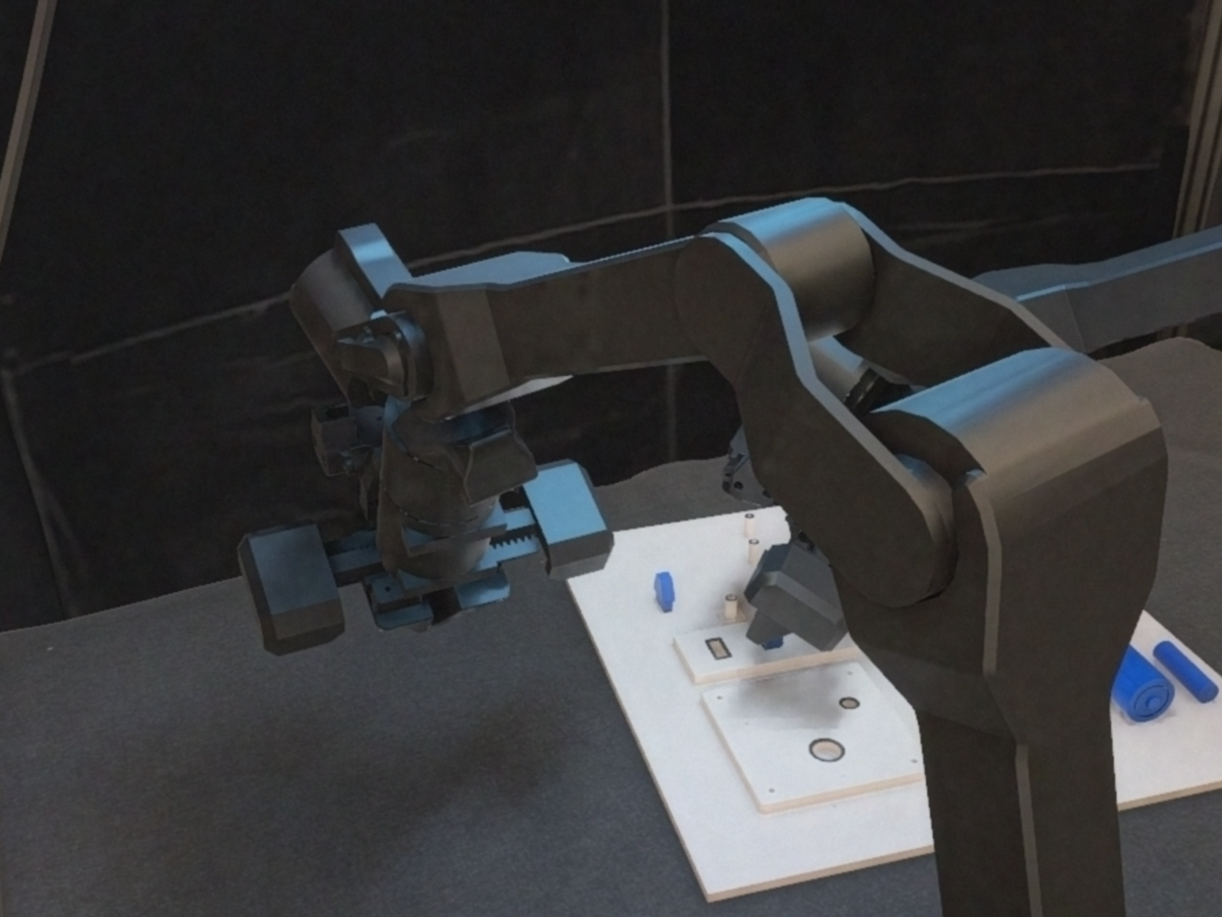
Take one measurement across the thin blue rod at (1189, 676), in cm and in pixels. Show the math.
Real span ≈ 5.0 cm
Edge pixels: (1157, 645), (1214, 699)
Span in the image = √((1214 − 1157)² + (699 − 645)²) = 79 px
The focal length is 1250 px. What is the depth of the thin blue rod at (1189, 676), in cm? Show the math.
Depth = focal length × real span / span in the image = 1250 × 5.0 / 79 = 79.1 cm
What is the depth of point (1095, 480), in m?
0.29
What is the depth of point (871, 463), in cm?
28.7
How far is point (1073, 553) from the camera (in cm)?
29.4
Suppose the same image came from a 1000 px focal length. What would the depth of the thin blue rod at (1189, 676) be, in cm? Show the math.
Depth = focal length × real span / span in the image = 1000 × 5.0 / 79 = 63.3 cm
